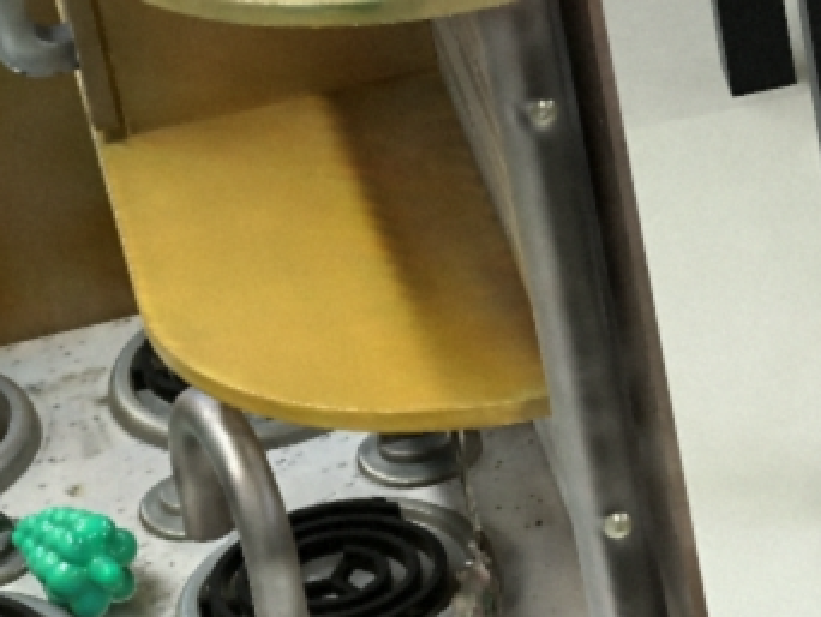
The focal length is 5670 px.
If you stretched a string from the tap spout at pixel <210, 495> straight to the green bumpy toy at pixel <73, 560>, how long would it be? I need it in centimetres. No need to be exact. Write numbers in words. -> Twenty centimetres.
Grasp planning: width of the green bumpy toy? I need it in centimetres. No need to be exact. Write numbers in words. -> Four centimetres.
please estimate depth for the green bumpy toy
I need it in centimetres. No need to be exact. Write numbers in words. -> Two hundred thirty-one centimetres.
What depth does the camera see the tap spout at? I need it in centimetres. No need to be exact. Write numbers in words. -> Two hundred thirteen centimetres.
